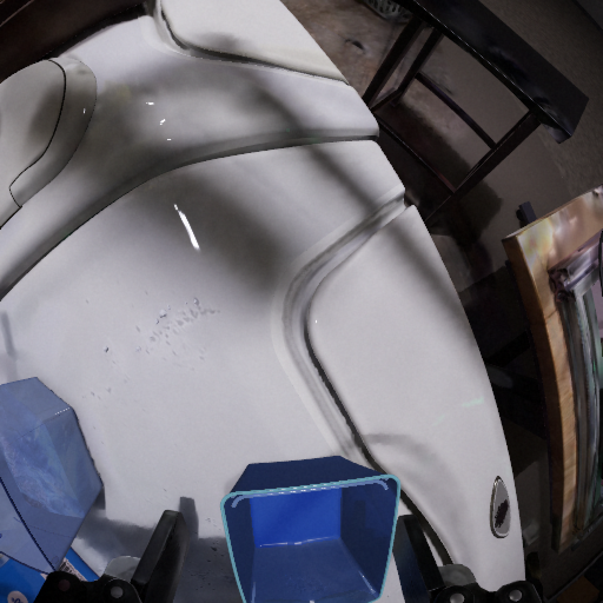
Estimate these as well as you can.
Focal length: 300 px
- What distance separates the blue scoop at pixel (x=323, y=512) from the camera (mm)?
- about 128 mm
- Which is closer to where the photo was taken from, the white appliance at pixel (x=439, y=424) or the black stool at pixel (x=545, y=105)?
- the white appliance
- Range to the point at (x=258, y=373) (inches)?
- about 5.1 in
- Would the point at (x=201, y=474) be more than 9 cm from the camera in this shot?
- yes
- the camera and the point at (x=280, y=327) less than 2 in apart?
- no
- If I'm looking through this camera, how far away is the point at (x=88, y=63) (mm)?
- about 111 mm
